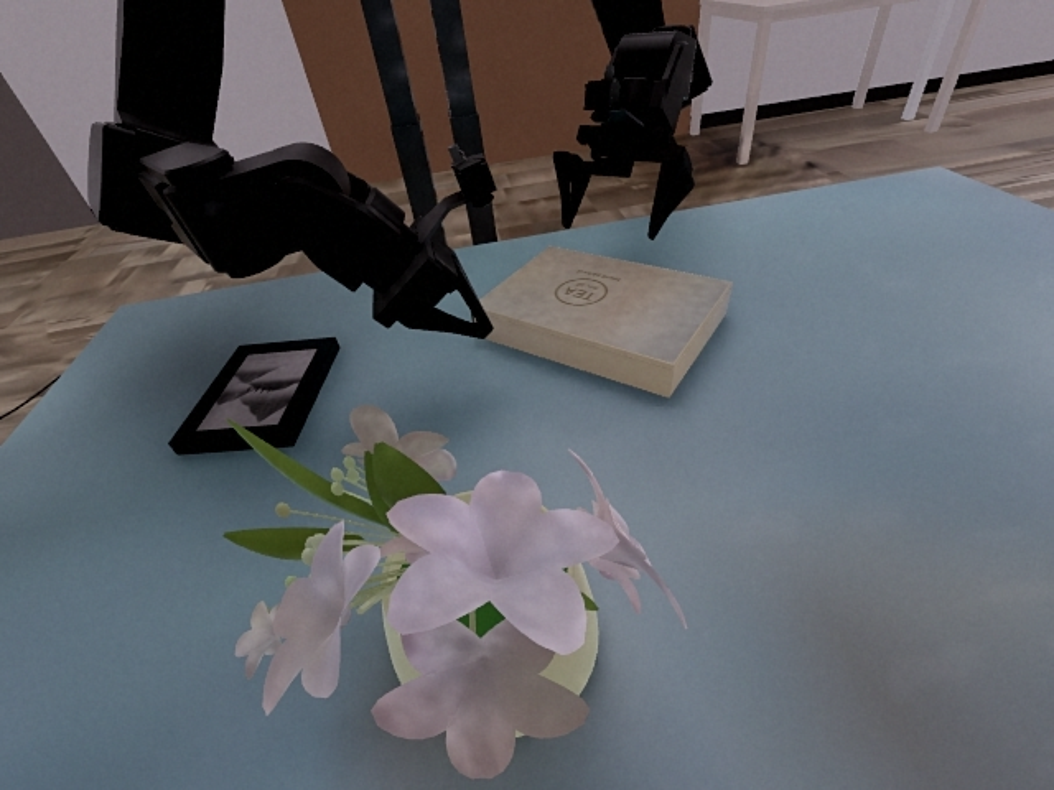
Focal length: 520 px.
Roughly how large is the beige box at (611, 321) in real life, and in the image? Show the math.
Physical span ≈ 22.9 cm
Edge pixels: (484, 296), (706, 340)
Span in the image = √((706 − 484)² + (340 − 296)²) = 226 px
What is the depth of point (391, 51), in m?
0.74
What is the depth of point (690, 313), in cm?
48.4
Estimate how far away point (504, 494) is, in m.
0.19
